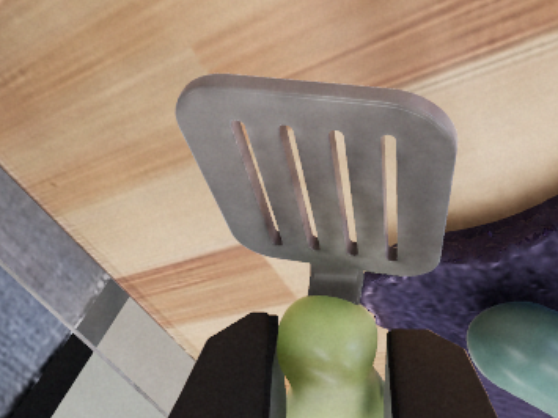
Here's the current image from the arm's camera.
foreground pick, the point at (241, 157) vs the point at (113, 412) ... point at (241, 157)
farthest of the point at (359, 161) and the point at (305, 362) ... point at (305, 362)
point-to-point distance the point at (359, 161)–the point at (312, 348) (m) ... 0.035
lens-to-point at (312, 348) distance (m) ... 0.091
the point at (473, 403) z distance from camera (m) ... 0.082
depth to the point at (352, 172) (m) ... 0.072
